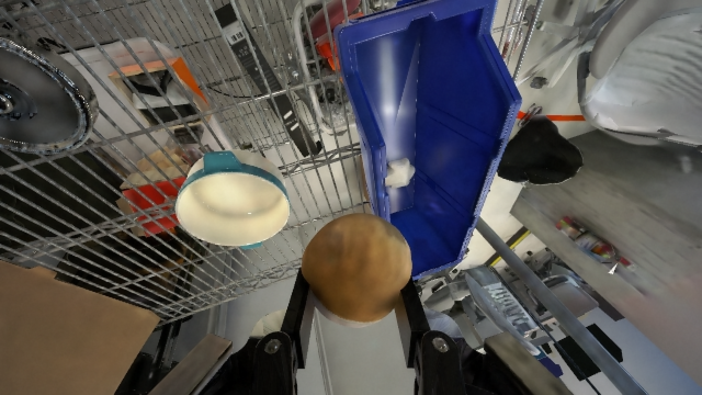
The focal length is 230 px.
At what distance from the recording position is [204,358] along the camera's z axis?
0.07m

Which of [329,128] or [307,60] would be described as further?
[329,128]

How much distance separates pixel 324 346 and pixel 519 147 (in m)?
1.60

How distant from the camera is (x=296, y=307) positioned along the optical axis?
92 mm

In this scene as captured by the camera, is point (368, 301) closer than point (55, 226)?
Yes

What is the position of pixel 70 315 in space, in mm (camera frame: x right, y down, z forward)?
(-436, 184, 352)

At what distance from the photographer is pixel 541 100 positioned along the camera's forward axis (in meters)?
1.35

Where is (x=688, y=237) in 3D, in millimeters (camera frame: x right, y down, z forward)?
(1682, 200, 1127)

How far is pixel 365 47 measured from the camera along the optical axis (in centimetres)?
24.9

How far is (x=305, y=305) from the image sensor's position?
0.09 m

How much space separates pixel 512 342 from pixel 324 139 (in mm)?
1105

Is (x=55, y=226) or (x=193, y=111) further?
(x=55, y=226)

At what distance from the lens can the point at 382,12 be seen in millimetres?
180

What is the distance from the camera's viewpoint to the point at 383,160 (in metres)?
0.19

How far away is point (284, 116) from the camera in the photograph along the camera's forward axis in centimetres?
73.9

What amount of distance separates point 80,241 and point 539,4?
670 mm

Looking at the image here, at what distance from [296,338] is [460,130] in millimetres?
267
